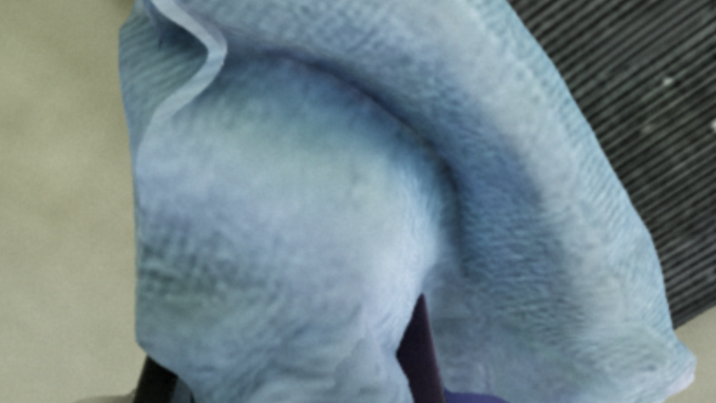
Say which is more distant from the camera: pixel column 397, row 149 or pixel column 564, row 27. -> pixel column 564, row 27
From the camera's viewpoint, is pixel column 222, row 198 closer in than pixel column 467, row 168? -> yes
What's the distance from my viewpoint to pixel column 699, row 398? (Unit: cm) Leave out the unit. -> 24.8
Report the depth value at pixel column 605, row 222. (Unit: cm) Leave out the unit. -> 13.2
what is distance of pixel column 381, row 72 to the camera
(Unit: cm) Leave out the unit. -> 11.3
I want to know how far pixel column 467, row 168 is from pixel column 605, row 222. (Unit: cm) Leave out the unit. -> 2.7
